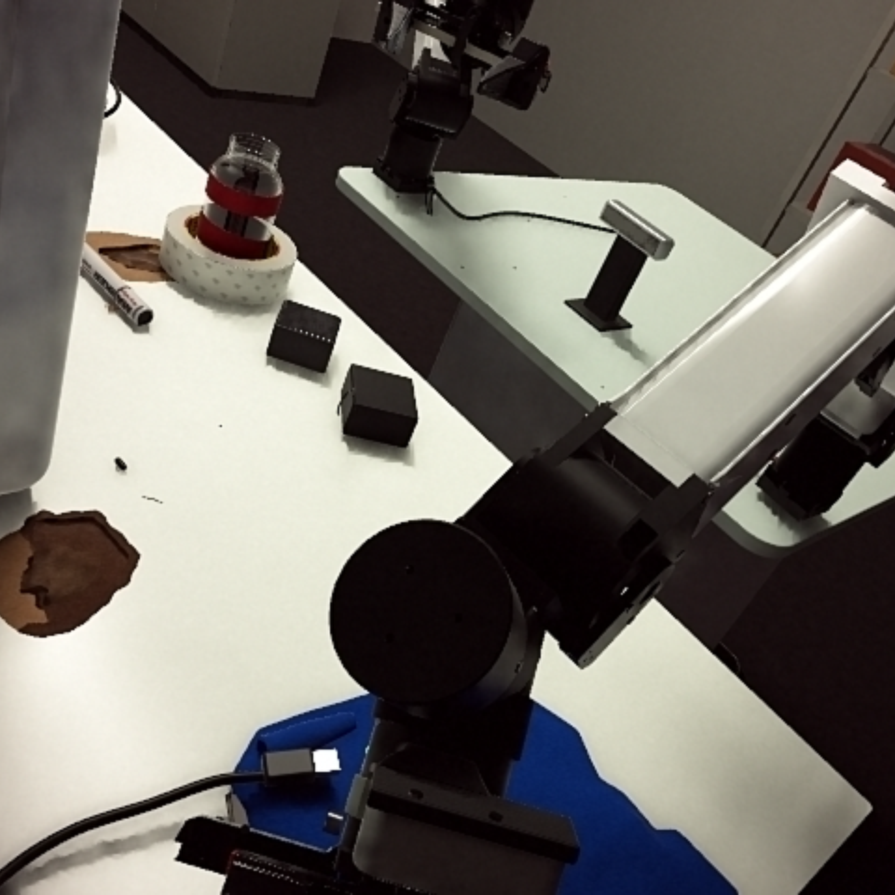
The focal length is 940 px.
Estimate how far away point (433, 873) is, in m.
0.282
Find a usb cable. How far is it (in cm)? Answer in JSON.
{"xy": [282, 761], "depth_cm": 44.3}
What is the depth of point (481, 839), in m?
0.282
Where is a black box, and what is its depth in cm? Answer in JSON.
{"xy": [299, 344], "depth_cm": 75.1}
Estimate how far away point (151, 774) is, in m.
0.443
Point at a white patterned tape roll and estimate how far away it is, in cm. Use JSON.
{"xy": [181, 250], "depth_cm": 78.5}
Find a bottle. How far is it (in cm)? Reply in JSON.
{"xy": [247, 165], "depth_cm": 76.6}
